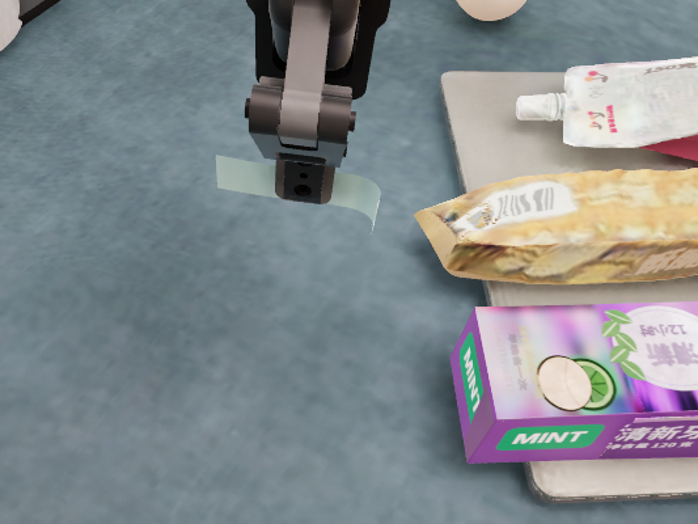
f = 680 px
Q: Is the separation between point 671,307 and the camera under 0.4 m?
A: Yes
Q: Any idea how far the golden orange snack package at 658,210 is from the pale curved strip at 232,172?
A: 0.226 m
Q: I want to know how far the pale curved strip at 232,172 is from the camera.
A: 0.269 m
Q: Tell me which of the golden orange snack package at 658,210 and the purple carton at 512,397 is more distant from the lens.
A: The golden orange snack package
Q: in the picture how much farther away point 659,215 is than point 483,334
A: 0.055 m
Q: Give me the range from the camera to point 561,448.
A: 0.305 m
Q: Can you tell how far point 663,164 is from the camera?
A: 0.442 m
